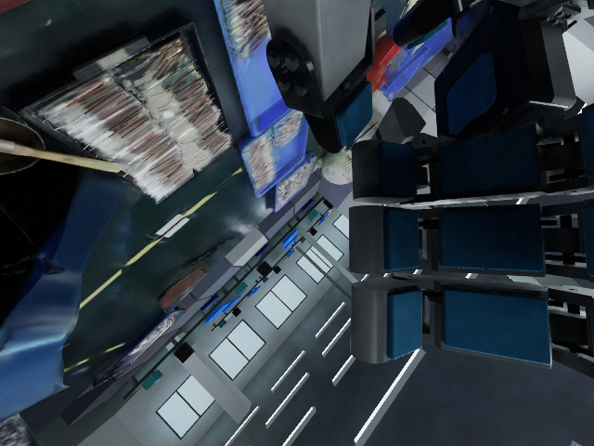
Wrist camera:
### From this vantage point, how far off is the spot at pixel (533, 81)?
0.142 m

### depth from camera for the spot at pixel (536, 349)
0.067 m

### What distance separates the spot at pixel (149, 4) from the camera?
0.265 m

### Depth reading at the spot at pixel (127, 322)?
0.914 m

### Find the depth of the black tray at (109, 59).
0.254 m

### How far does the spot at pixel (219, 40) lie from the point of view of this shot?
0.350 m

